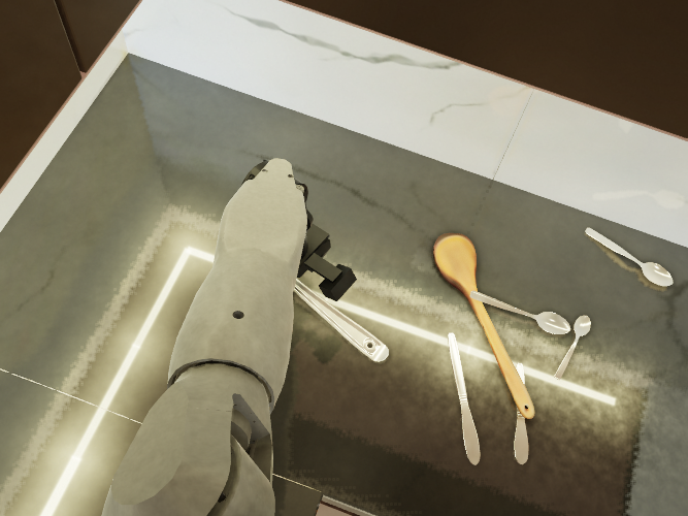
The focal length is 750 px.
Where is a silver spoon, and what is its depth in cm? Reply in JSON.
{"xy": [555, 320], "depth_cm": 113.8}
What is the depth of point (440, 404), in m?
1.06
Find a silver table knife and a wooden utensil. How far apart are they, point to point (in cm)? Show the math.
Silver table knife: pixel (471, 442), depth: about 103.5 cm
Wooden utensil: pixel (463, 259), depth: about 116.9 cm
Offset across the image: about 24.4 cm
Depth offset = 116.9 - 103.5 = 13.4 cm
Total distance = sqrt(offset across the image^2 + depth offset^2) = sqrt(24.4^2 + 13.4^2) = 27.8 cm
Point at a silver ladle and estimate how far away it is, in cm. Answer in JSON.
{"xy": [339, 321], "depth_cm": 109.6}
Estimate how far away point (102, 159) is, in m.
1.19
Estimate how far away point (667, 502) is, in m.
1.03
